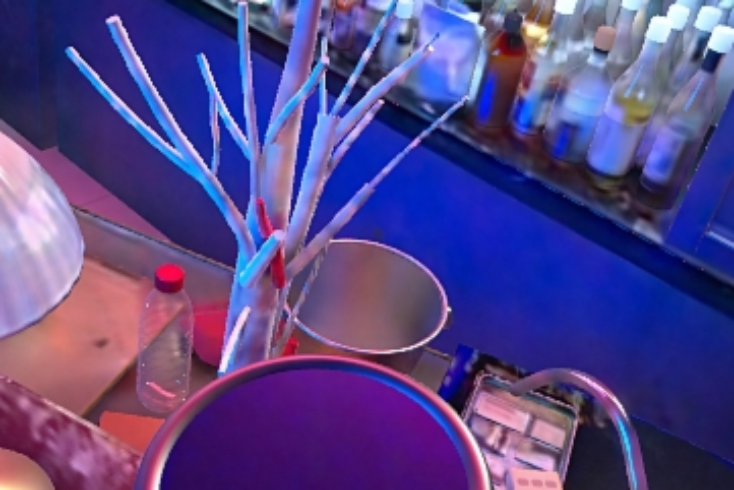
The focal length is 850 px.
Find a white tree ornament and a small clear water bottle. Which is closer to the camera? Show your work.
White tree ornament: pixel (265, 275), depth ≈ 41.5 cm
Small clear water bottle: pixel (161, 391), depth ≈ 96.6 cm
Depths: 41.5 < 96.6
Closer: white tree ornament
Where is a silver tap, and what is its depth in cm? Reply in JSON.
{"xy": [633, 448], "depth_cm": 49.4}
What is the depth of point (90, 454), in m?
0.633
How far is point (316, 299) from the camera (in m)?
1.059
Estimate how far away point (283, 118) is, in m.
0.357
